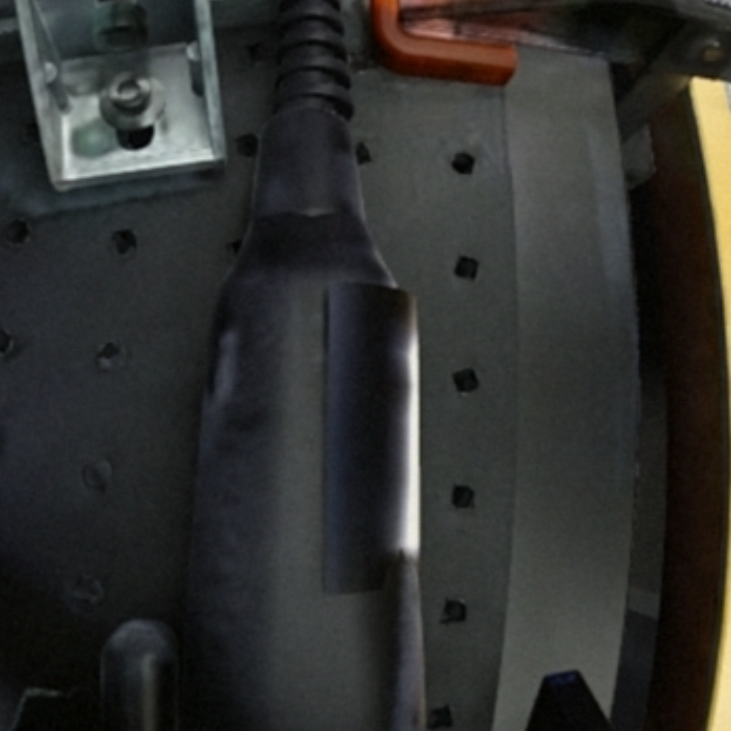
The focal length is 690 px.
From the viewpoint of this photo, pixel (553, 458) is 16.5 centimetres away.
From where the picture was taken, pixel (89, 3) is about 11.8 centimetres away.
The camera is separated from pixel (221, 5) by 14.0 centimetres.
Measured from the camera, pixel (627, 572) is 16.6 centimetres away.
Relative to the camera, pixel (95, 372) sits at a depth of 13.7 centimetres.
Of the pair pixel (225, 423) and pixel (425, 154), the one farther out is pixel (425, 154).
